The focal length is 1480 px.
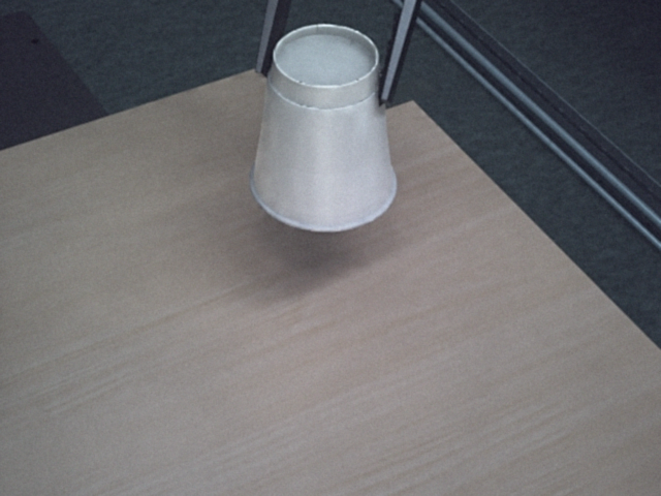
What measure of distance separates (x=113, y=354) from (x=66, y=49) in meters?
1.51

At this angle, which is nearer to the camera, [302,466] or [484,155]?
[302,466]

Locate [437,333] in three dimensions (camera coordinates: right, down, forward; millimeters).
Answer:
(64, 51, 884)

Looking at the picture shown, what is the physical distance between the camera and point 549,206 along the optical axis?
208.3 cm

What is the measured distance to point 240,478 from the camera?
31.49 inches

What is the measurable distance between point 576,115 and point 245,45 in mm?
532

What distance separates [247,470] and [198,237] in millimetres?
185

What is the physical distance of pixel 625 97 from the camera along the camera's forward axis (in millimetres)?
2268

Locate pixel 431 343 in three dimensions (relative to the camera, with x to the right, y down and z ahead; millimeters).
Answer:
(60, 57, 878)

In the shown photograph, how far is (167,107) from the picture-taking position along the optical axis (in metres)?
1.02

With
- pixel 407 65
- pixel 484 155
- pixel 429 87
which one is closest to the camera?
pixel 429 87

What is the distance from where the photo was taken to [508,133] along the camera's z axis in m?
2.19

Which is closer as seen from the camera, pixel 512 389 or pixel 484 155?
pixel 512 389

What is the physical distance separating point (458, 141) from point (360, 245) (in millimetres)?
1263

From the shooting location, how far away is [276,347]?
2.851 ft

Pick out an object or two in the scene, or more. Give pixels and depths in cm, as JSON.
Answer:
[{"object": "white paper cup", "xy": [313, 95], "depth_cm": 80.1}]

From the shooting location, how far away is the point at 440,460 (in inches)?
32.12

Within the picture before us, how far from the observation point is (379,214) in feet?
2.82
